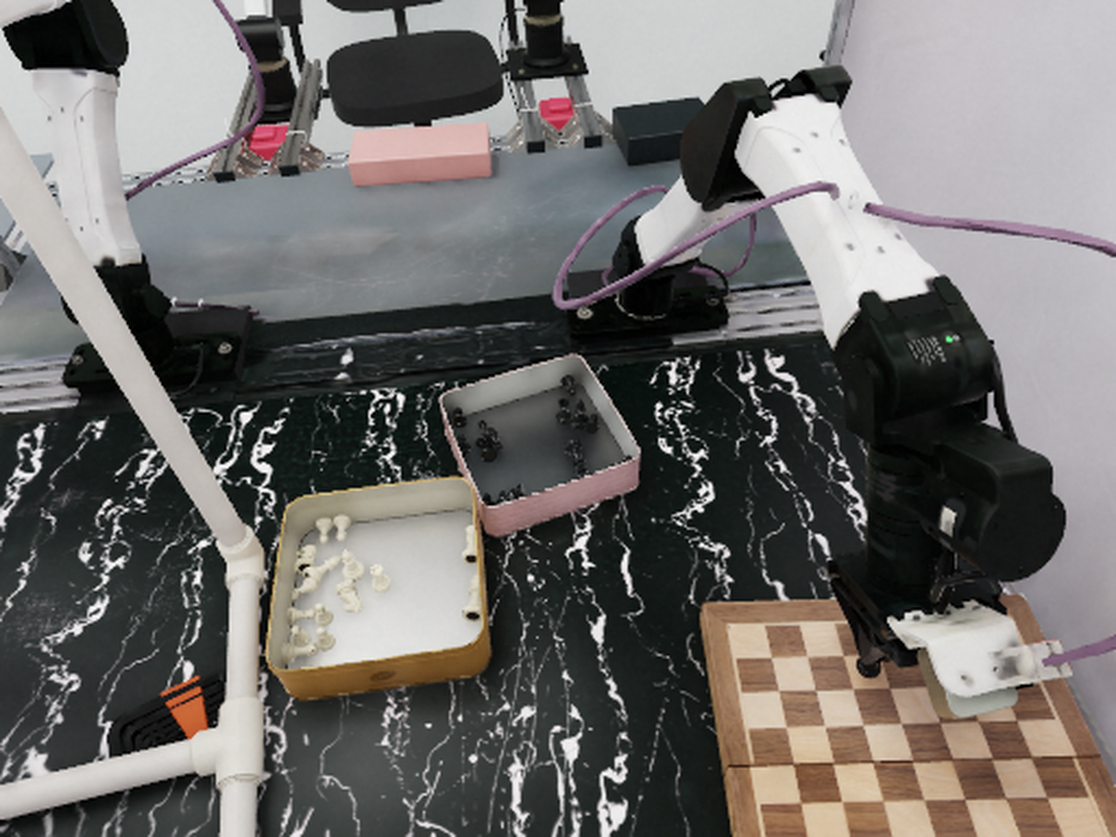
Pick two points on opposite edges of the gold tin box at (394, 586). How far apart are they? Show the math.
Real size ≈ 19.4 cm
Edge pixels: (272, 602), (485, 575)
Size in the image = √((485 − 272)² + (602 − 575)²) = 215 px
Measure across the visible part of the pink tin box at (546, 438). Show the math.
Real size ≈ 18.3 cm
Edge pixels: (460, 469), (618, 413)
Size in the image = √((618 − 460)² + (469 − 413)²) = 168 px
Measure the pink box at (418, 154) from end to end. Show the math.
Real size ≈ 21.9 cm
Edge pixels: (349, 159), (489, 149)
Size in the image = √((489 − 349)² + (159 − 149)²) = 140 px
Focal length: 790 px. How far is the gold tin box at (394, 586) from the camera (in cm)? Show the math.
Distance from the camera = focal length × real size / size in the image = 790 × 19.4 / 215 = 71.3 cm
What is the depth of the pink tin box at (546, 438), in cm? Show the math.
Distance from the camera = focal length × real size / size in the image = 790 × 18.3 / 168 = 86.1 cm
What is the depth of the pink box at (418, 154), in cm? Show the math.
Distance from the camera = focal length × real size / size in the image = 790 × 21.9 / 140 = 123.6 cm
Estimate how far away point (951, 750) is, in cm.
61.1
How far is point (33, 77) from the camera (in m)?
0.787
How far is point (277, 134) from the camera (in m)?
1.420
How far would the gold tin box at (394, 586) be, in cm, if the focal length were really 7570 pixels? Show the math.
Distance from the camera = focal length × real size / size in the image = 7570 × 19.4 / 215 = 683.1 cm
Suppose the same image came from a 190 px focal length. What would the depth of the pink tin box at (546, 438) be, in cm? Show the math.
Distance from the camera = focal length × real size / size in the image = 190 × 18.3 / 168 = 20.7 cm
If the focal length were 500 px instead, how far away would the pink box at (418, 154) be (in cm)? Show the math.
Distance from the camera = focal length × real size / size in the image = 500 × 21.9 / 140 = 78.2 cm
